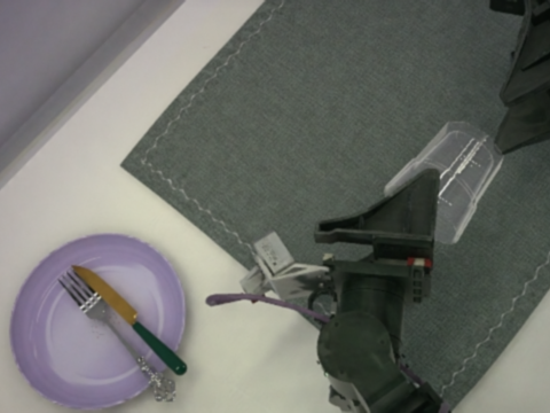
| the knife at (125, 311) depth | 96.9 cm |
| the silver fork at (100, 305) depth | 99.4 cm |
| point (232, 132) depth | 105.8 cm |
